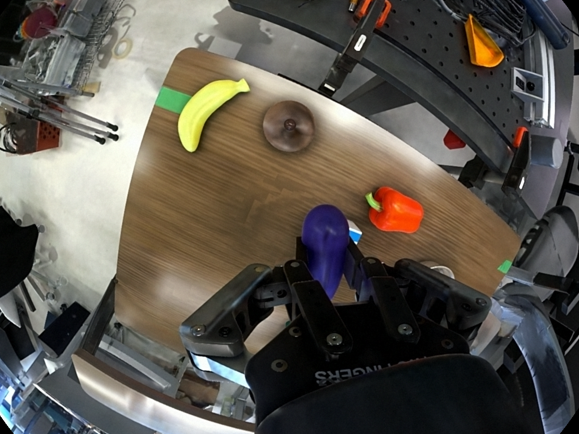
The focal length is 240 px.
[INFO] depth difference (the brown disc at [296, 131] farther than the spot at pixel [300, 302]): 14.4 cm.
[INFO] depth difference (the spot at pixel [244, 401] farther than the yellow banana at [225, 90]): 111.6 cm.
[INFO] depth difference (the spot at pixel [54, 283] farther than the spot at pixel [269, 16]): 80.7 cm.
